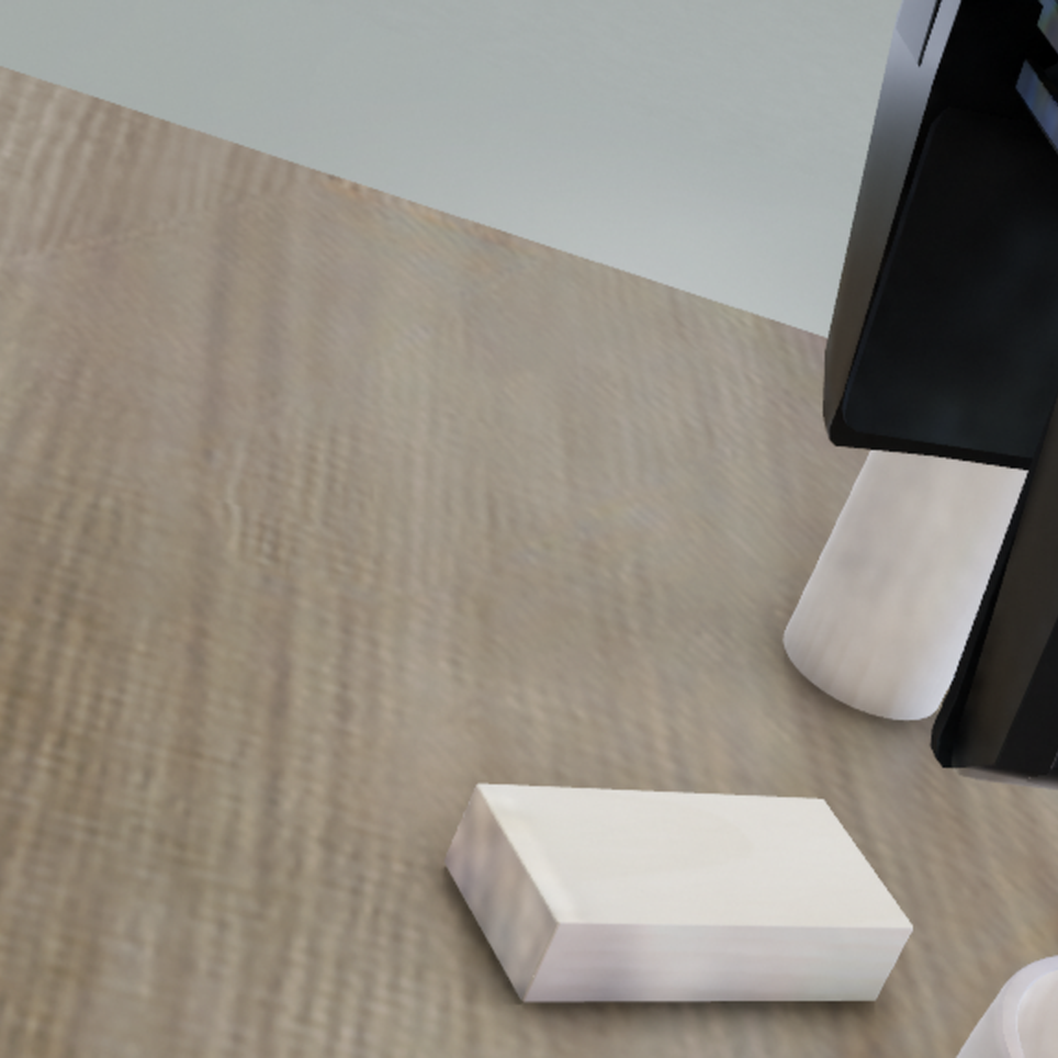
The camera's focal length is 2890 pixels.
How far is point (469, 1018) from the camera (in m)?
0.381
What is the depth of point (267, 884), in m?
0.388
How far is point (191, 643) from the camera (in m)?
0.431
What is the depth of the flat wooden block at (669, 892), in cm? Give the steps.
Actual size ≈ 6.3 cm
Opposite edges: (461, 892), (889, 892)
Size in the image = 889 − 461 = 428 px
Depth = focal length × actual size ÷ size in the image = 2890 × 6.3 ÷ 428 = 42.5 cm
